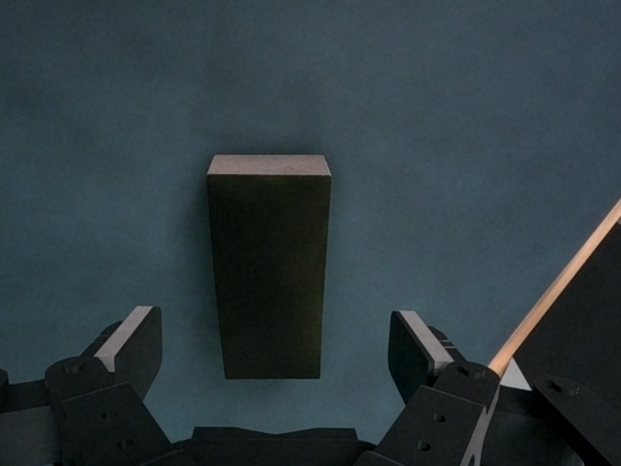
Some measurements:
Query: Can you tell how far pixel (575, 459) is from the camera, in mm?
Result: Approximately 99 millimeters
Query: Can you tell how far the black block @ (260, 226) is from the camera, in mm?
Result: Approximately 175 millimeters
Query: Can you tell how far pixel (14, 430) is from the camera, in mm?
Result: Approximately 92 millimeters
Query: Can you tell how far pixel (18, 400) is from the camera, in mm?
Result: Approximately 95 millimeters
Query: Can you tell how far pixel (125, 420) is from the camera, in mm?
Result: Approximately 75 millimeters
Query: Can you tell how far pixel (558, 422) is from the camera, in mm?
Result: Approximately 93 millimeters
